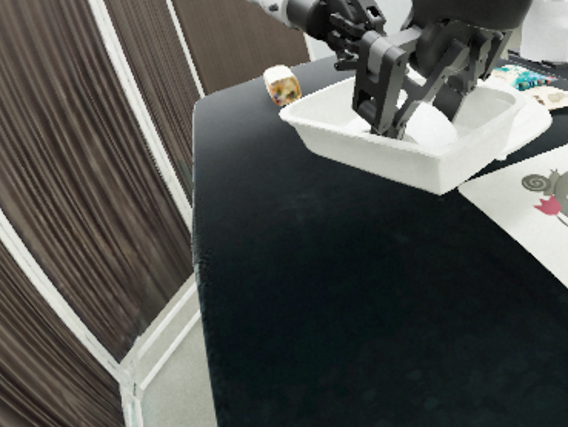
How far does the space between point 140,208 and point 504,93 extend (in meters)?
1.11

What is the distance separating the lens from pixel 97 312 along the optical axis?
106.2 cm

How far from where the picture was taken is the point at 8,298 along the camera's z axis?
727 millimetres

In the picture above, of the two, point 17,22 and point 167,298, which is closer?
point 17,22

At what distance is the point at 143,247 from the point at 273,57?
98.3 centimetres

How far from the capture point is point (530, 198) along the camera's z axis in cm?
35.6

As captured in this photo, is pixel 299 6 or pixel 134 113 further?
pixel 134 113

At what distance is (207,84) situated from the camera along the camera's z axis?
65.89 inches

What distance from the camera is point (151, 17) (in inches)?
51.22

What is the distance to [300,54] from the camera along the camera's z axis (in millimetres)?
1662

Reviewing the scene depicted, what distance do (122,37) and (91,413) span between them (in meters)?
1.06

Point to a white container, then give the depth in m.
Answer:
(476,113), 0.287 m

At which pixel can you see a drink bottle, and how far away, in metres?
(285, 94), 0.795 metres

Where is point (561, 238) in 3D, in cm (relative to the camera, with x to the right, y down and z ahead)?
(25.0, 1.8, 29.9)

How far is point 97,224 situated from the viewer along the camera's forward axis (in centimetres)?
105.9

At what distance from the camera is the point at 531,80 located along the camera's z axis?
0.54 m

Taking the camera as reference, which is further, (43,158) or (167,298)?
(167,298)

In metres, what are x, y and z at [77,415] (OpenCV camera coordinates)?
(-0.497, 0.461, 0.768)

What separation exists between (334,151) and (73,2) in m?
1.02
